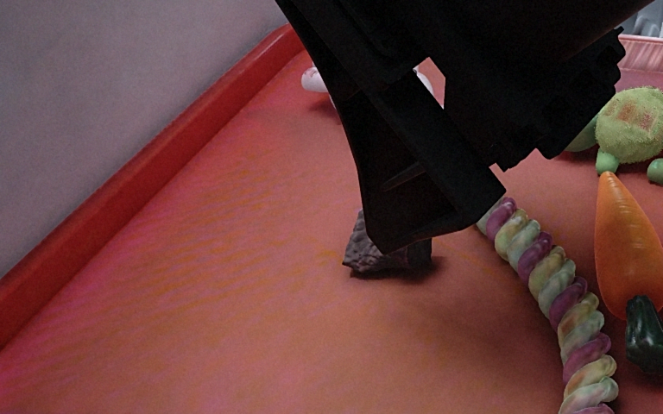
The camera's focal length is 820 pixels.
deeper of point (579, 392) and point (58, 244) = point (58, 244)
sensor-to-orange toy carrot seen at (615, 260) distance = 32.3 centimetres
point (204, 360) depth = 33.2 centimetres
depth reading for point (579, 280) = 33.2 centimetres
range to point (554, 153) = 26.2 centimetres
